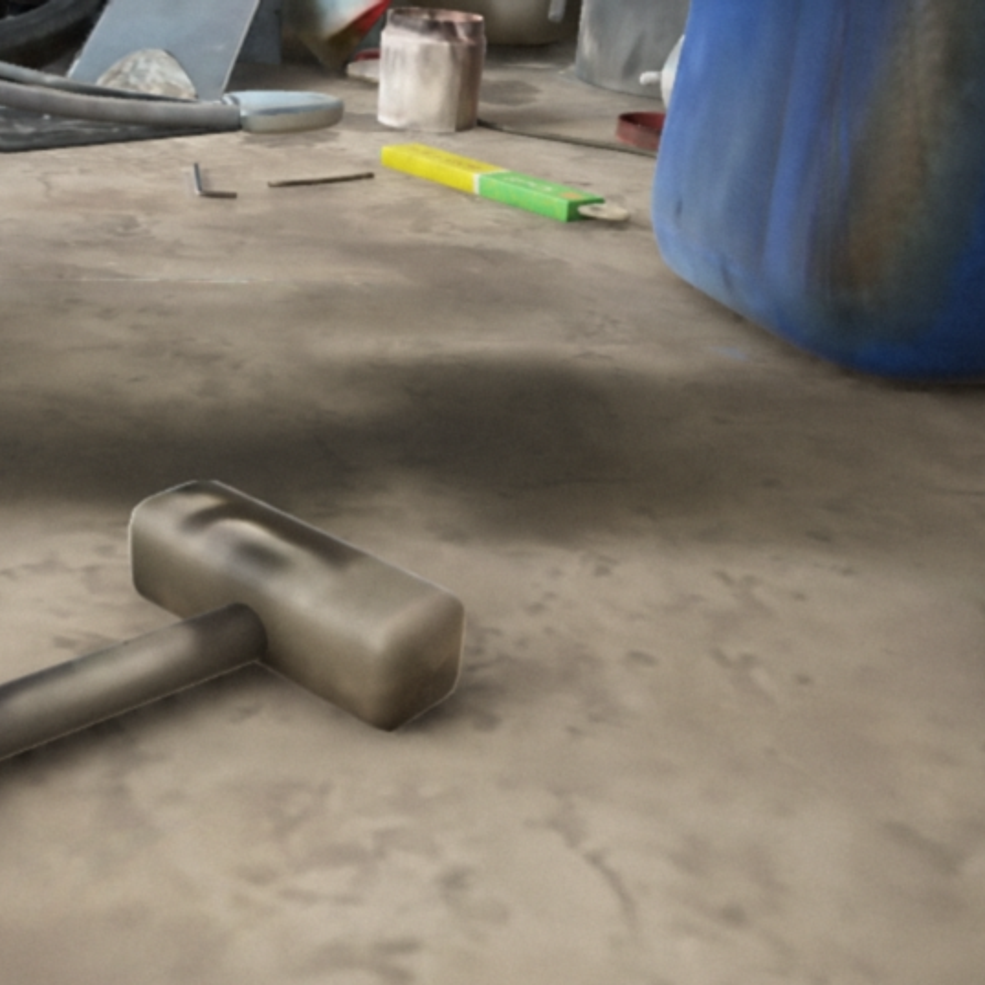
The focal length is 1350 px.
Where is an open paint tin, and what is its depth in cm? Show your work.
Location: (435, 72)
Edges: (380, 67), (482, 73)
Span in pixels = √((482 − 380)² + (73 − 67)²) = 102 px
Actual span ≈ 9.7 cm
Distance = focal length × actual span / span in pixels = 1350 × 9.7 / 102 = 128.4 cm
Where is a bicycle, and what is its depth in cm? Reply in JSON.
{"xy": [123, 112], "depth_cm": 71.2}
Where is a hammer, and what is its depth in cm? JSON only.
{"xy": [230, 553], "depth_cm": 43.6}
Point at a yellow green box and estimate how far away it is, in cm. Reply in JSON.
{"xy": [492, 177], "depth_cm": 104.7}
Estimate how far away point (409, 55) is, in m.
1.248
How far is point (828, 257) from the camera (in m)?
0.706
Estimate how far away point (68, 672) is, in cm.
39.2
